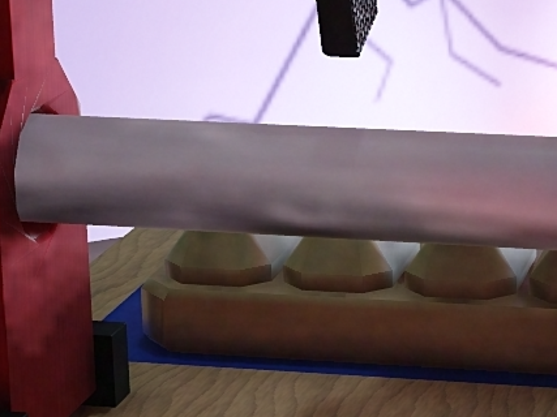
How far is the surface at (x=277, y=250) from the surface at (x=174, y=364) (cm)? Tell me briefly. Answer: Looks like 3.9 centimetres.
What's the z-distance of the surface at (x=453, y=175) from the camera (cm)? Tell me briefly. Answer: Depth: 39.3 centimetres.
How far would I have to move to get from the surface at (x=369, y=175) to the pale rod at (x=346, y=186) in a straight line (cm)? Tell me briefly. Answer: Around 0.5 centimetres, point to point.
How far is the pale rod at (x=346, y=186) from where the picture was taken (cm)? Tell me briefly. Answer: 39.8 centimetres.
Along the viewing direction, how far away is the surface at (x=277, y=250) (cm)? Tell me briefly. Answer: Depth: 50.4 centimetres.
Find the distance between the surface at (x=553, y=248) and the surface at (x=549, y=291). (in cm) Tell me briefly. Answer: Around 8.0 centimetres.
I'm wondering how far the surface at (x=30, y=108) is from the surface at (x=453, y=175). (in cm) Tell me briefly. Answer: About 8.8 centimetres.
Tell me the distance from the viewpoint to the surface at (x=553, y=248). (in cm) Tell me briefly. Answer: 39.5 centimetres.
